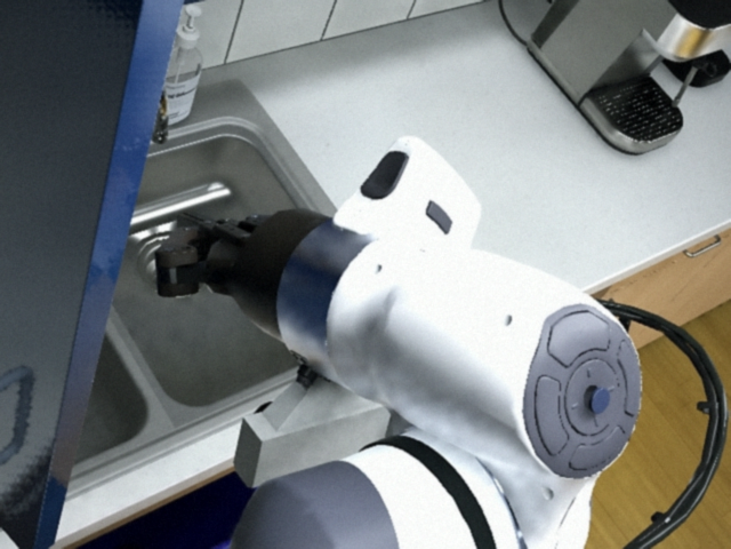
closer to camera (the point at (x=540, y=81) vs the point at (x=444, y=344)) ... The point at (x=444, y=344).
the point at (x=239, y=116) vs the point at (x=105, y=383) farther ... The point at (x=239, y=116).
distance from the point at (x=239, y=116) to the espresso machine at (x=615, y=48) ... 0.69 m.
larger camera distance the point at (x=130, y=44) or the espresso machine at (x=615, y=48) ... The espresso machine at (x=615, y=48).
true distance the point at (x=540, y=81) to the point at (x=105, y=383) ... 1.03 m.
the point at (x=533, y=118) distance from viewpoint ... 2.00 m.
